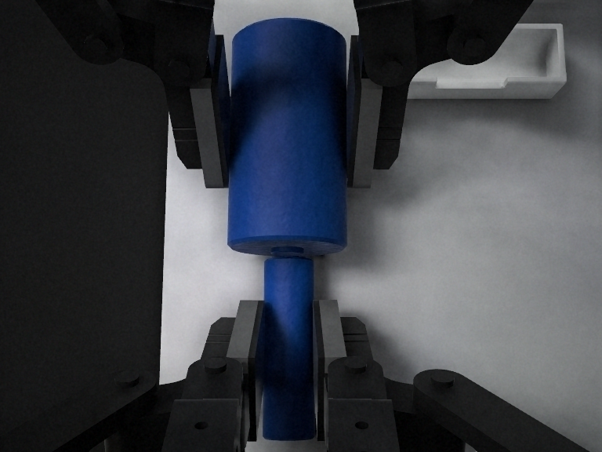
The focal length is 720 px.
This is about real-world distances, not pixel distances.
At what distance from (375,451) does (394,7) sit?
92mm

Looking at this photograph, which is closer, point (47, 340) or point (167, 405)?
point (167, 405)

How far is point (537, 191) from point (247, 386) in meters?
0.110

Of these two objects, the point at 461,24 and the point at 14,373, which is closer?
the point at 461,24

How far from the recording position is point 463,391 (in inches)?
5.87

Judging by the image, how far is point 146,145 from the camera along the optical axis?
228 mm

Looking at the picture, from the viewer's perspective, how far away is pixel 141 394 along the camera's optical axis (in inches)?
5.83

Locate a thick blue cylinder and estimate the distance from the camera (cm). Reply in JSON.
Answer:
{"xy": [282, 107], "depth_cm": 18.8}

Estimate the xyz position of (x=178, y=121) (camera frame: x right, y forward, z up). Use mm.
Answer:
(-32, 187, 27)

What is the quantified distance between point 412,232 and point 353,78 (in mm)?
58

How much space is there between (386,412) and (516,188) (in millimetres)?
109

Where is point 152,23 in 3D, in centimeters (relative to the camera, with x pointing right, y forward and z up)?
(-3.4, 16.5, 4.6)

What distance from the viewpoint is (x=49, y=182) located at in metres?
0.225

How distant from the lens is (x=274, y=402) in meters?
0.193

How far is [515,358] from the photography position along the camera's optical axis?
0.209 m

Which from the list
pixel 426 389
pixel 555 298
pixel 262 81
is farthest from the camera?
pixel 555 298

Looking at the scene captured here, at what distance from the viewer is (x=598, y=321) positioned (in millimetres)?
211

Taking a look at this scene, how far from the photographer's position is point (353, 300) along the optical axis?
0.212 metres
